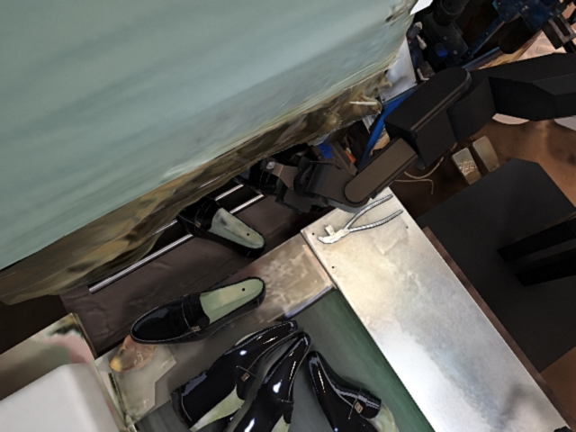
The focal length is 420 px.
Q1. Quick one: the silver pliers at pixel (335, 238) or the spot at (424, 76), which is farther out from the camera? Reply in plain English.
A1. It would be the spot at (424, 76).

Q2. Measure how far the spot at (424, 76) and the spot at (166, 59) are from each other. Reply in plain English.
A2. ~98.6 cm

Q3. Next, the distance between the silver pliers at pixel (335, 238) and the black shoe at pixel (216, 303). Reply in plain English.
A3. That's roughly 27.8 cm.

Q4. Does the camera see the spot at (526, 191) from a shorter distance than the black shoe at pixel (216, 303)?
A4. no

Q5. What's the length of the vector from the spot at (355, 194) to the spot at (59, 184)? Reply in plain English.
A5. Around 46.3 cm, point to point.

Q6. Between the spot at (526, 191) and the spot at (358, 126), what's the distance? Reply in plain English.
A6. Close to 66.8 cm.

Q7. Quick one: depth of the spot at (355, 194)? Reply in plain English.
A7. About 74.3 cm.

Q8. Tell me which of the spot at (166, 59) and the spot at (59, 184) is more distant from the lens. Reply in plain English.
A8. The spot at (59, 184), it's more distant.

